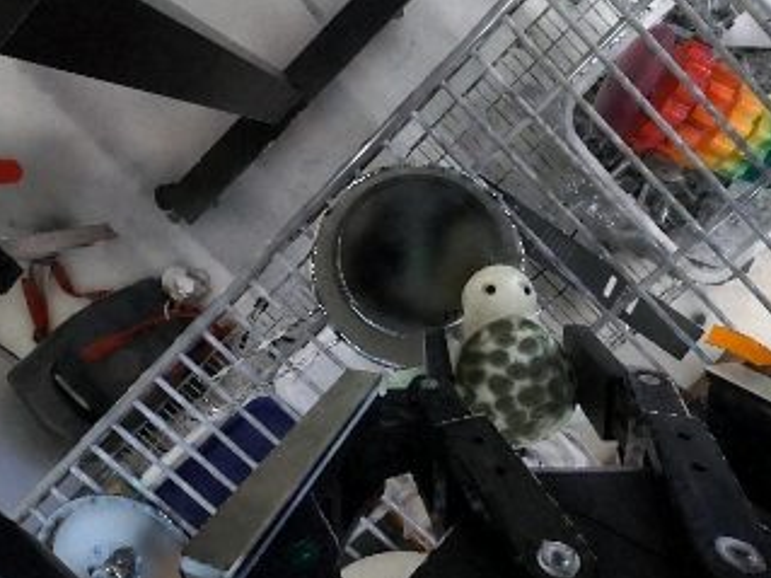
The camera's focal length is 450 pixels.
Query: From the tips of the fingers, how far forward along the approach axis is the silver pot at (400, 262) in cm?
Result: 6.8
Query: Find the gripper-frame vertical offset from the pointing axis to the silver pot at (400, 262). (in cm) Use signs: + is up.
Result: 1.5
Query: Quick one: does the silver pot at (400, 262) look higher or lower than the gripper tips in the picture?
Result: higher
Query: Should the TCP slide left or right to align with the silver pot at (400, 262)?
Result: left
